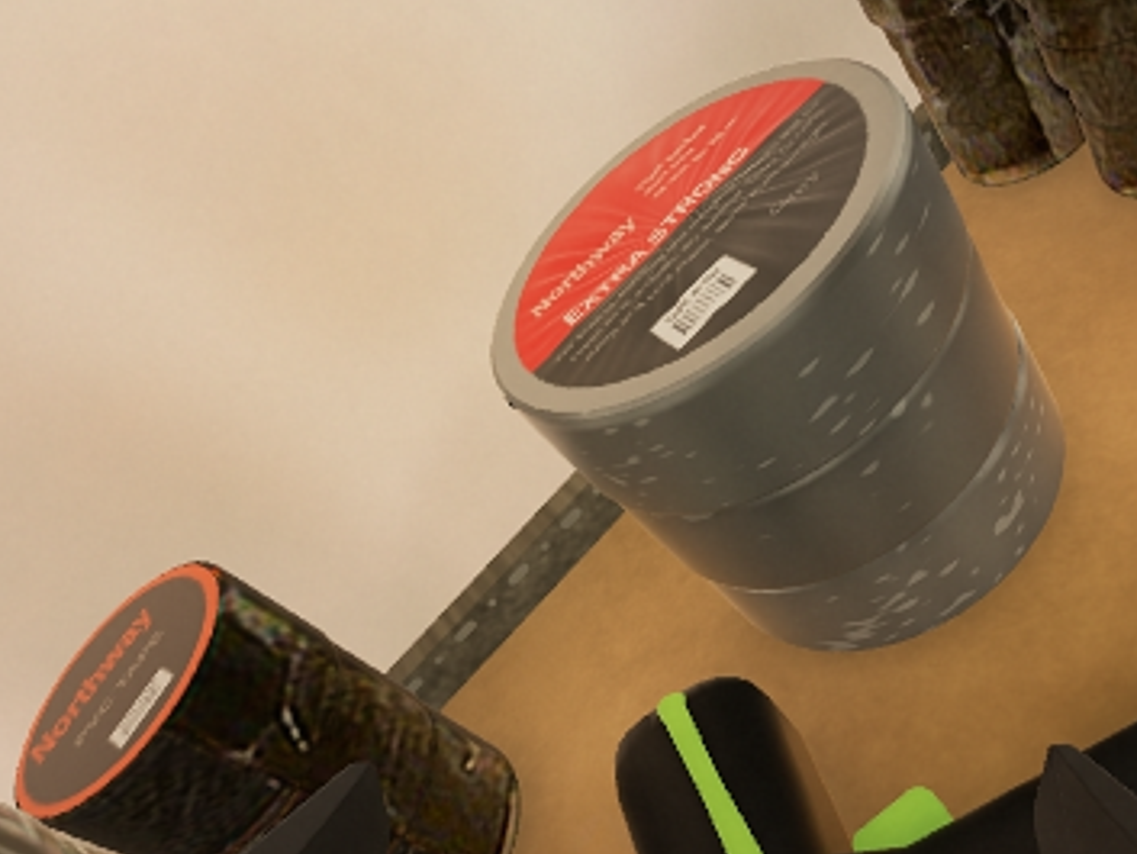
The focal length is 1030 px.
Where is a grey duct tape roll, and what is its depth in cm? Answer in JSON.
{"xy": [758, 310], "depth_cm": 26.6}
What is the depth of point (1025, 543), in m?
0.358
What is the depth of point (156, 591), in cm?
36.6
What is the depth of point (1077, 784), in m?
0.125
